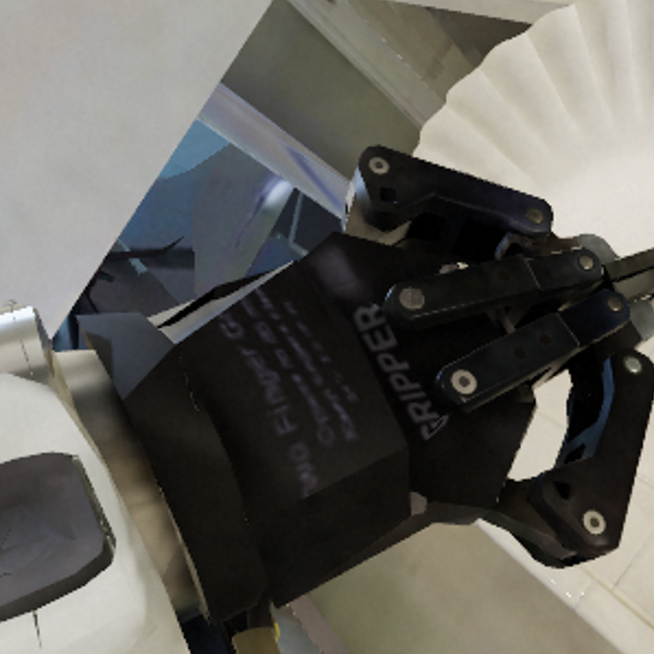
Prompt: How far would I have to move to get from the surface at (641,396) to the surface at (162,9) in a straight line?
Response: 19.5 inches

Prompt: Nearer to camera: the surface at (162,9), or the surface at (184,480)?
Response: The surface at (184,480)

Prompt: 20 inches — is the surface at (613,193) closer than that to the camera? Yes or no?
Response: Yes

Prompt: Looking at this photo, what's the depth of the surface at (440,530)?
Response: 74.1 inches

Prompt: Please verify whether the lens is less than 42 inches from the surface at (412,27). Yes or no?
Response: No

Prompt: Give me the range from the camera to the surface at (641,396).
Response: 6.9 inches

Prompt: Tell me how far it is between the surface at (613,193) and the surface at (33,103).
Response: 17.0 inches

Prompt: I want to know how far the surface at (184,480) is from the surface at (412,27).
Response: 69.9 inches

